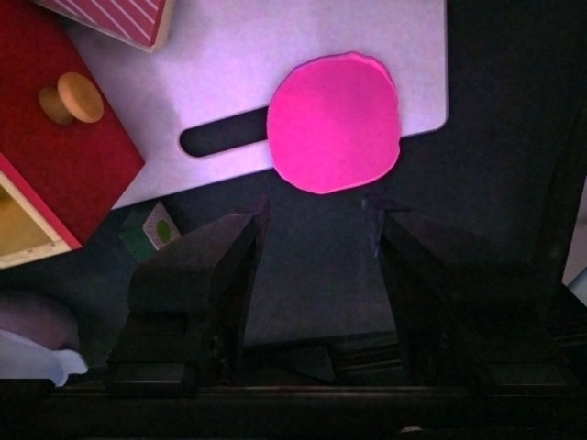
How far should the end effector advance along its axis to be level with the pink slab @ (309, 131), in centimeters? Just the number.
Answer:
7.6
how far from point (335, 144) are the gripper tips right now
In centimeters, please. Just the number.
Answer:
7.8
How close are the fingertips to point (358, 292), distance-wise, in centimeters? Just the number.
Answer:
19.6
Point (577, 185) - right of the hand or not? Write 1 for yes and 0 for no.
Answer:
1
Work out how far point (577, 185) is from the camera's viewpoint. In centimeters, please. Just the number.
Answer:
25.0
